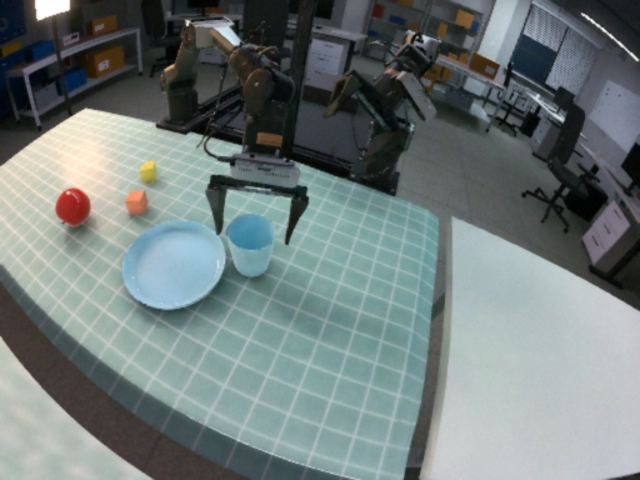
Seen from the camera, the blue cup at (246, 233) lies at a depth of 47.3 cm.
The distance of the blue cup at (246, 233) from the blue plate at (153, 278) is about 17.7 cm.
Pixel (349, 370) sits 39.0 cm from the camera.
From the orange cube at (139, 205) to the red apple at (71, 206) it is 14.4 cm.
From the lens, the red apple at (71, 206) is about 41.4 cm away.
Relative to the camera, the orange cube at (139, 205) sits at a depth of 49.9 cm.
Taking depth into account, pixel (510, 353) and pixel (353, 153) are 67.5 cm apart.
